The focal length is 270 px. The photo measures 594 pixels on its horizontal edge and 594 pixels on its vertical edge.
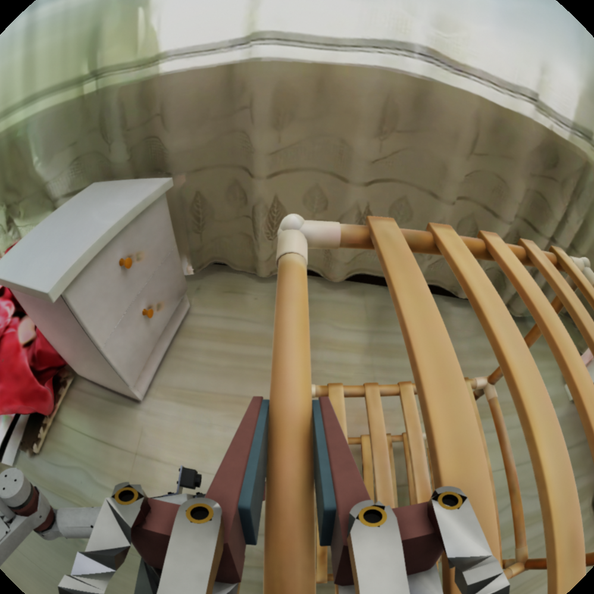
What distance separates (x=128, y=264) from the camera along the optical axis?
48.5 centimetres

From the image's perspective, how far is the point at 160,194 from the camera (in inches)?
22.10

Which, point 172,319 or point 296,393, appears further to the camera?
point 172,319

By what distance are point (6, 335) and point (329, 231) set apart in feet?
3.021

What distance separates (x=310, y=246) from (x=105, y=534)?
0.183 meters

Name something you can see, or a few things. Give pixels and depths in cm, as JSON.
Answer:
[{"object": "white cabinet", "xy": [101, 302], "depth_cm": 44.3}, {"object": "wooden slatted shelf rack", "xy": [288, 553], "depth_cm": 5.8}, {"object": "red blanket", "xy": [0, 372], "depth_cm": 42.0}]

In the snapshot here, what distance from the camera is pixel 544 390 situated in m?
0.089

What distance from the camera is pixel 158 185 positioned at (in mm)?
557

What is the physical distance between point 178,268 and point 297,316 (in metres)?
0.717

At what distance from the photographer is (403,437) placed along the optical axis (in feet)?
1.799

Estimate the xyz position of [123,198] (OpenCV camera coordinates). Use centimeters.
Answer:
(-39.4, -22.6, 51.2)

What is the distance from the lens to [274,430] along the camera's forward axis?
92 millimetres

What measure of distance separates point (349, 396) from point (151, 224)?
0.563 m

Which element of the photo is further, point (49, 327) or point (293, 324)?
point (49, 327)

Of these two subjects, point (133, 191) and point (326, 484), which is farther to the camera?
point (133, 191)

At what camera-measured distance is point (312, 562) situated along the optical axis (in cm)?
5.9

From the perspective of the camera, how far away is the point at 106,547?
0.091ft

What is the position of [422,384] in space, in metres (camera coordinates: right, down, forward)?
(0.050, 0.034, 0.097)
